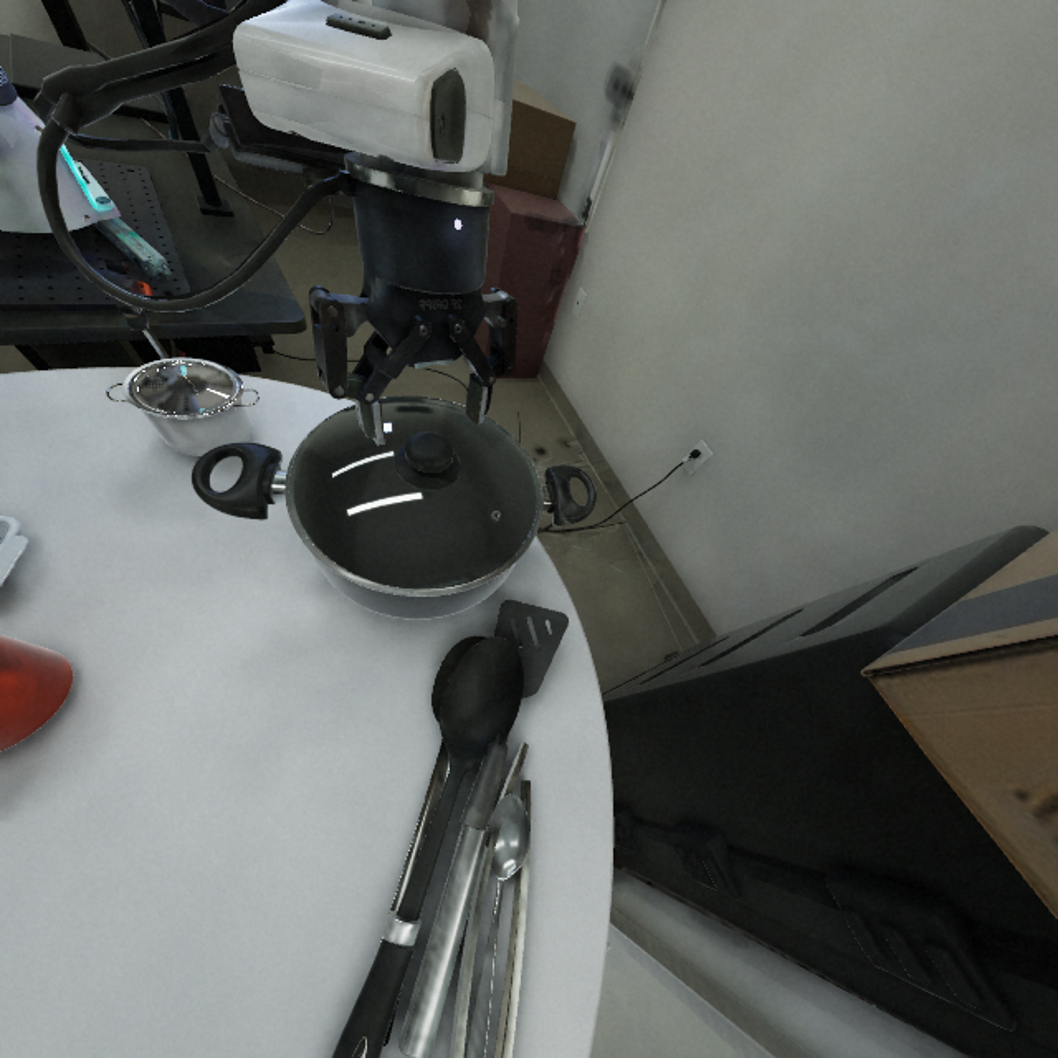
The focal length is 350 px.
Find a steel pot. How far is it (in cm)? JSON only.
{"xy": [207, 430], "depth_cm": 39.7}
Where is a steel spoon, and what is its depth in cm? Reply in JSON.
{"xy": [509, 819], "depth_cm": 30.4}
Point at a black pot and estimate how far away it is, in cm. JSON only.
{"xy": [257, 467], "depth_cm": 31.6}
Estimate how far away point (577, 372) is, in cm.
168.0
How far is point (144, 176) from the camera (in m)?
0.646
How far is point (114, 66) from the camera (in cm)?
14.0
